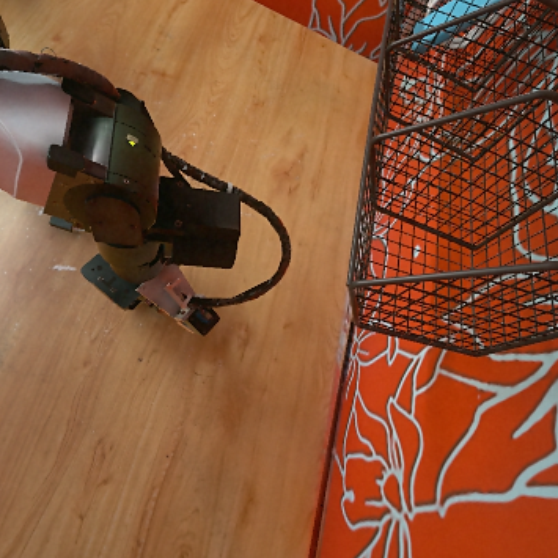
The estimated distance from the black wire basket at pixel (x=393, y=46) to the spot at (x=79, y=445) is 20.0 inches.
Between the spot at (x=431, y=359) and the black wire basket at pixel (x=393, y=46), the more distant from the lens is the spot at (x=431, y=359).
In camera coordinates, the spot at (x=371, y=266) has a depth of 23.8 inches.
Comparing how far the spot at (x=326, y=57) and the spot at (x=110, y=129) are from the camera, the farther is the spot at (x=326, y=57).
